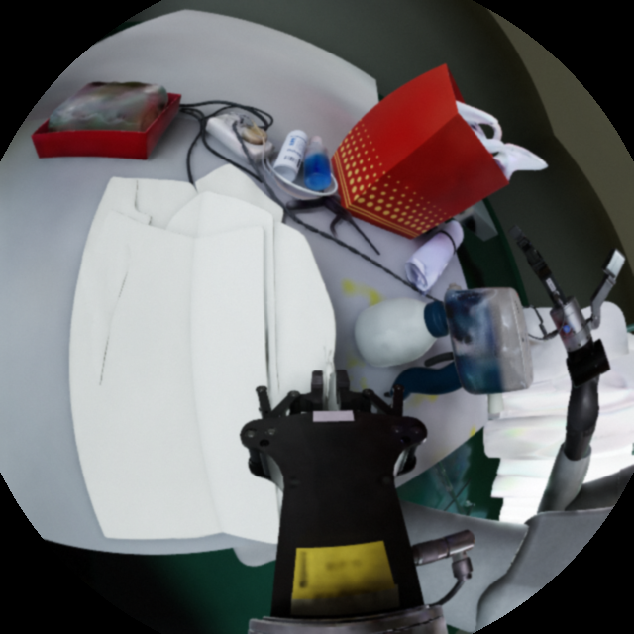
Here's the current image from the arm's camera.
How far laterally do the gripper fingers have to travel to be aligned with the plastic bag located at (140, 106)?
That's 250 millimeters to the left.
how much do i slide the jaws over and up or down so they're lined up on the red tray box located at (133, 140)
Move 249 millimeters to the left and 256 millimeters up.
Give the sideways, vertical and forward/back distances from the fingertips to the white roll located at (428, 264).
That's 202 millimeters to the right, 60 millimeters up and 282 millimeters forward.
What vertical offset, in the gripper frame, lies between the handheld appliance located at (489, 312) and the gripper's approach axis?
Approximately 42 millimeters up.
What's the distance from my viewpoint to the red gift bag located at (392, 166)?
The camera is 289 millimeters from the red gift bag located at (392, 166).
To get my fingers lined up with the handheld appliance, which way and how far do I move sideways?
153 millimeters to the right, approximately.
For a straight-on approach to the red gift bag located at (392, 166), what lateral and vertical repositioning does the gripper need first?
99 millimeters to the right and 209 millimeters up should do it.
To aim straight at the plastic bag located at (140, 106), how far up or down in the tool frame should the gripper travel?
Roughly 314 millimeters up.
